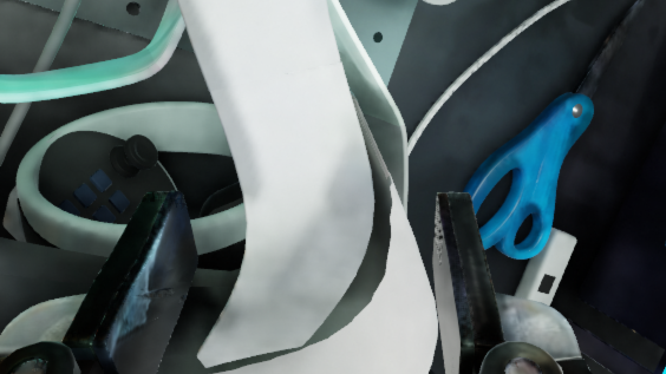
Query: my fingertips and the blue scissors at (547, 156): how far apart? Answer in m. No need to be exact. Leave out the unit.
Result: 0.25
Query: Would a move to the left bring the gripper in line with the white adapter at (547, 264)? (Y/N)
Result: N.
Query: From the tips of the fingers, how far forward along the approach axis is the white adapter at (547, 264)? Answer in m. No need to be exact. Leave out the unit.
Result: 0.16
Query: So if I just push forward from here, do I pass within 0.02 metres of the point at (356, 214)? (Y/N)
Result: Y.
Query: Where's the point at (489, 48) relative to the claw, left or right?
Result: right
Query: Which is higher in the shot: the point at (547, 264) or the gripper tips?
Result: The gripper tips.
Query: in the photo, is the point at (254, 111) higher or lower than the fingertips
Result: Higher.
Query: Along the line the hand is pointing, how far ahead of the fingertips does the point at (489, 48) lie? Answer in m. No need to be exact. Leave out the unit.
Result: 0.20
